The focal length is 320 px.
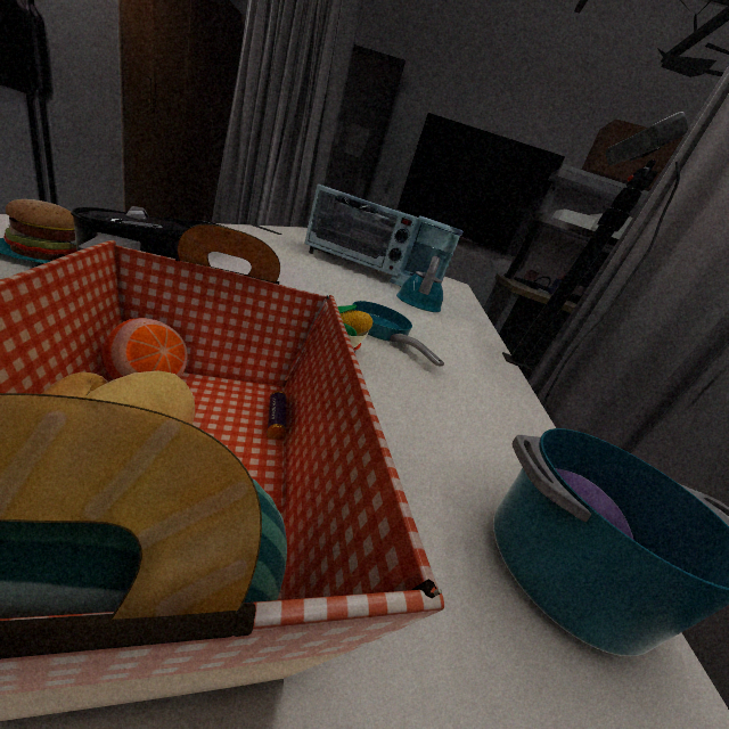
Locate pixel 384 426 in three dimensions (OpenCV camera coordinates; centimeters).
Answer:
(2.0, 6.2, 31.7)

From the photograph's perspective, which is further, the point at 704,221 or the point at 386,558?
the point at 704,221

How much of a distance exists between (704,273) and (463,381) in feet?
3.290

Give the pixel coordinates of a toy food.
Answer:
(50, 212)

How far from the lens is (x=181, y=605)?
6.4 cm

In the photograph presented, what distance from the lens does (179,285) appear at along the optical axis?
26.6 cm

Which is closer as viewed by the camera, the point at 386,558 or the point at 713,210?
the point at 386,558

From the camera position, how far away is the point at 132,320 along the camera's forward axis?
23.2 cm

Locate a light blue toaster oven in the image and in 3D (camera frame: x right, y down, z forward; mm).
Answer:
(384, 245), at (60, -356, 955)

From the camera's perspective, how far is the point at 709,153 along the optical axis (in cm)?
108.3

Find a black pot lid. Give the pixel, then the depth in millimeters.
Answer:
(132,222), 352 millimeters

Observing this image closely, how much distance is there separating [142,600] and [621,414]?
4.409ft

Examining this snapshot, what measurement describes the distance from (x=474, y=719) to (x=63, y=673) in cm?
16.2

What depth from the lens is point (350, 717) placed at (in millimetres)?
131

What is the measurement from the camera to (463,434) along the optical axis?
34.9 cm

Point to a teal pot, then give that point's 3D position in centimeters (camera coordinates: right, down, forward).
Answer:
[563,539], at (11.1, 9.7, 17.8)

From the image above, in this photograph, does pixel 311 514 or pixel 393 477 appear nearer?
pixel 393 477

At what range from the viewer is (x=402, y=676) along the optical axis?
0.484 feet

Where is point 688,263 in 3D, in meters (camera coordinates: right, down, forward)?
(1.042, -0.324, 1.027)

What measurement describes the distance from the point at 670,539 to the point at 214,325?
1.238 feet

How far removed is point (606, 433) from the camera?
109.1cm
